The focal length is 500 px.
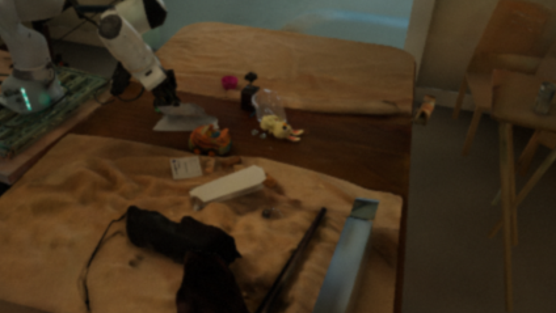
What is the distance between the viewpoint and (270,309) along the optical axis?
1.014 metres

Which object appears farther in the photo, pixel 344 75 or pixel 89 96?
pixel 344 75

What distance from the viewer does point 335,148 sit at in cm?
152.0

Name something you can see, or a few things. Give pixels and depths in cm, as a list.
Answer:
- dark elongated bag [176, 244]: 111.0 cm
- white paper package [203, 194]: 124.5 cm
- dark jagged cloth [214, 301]: 99.1 cm
- long dark rod [299, 250]: 113.8 cm
- long box [345, 267]: 103.6 cm

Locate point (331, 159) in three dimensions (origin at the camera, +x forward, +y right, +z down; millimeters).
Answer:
(1477, 155, 8)

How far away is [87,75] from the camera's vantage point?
184.8cm

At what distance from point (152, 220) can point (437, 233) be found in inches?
61.07

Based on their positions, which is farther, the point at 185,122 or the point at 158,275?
the point at 185,122

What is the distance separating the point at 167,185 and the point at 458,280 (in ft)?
4.480

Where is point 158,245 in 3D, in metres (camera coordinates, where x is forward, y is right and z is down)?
(1.122, -0.269, 0.200)

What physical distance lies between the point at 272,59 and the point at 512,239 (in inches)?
52.05

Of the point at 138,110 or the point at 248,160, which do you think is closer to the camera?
the point at 248,160

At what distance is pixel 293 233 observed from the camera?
1.216m

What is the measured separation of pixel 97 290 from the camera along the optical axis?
1.051 meters

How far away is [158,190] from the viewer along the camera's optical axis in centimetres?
130.2

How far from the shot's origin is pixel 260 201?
130.9 cm

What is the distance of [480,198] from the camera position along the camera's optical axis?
2.516m

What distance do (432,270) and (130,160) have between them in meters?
1.379
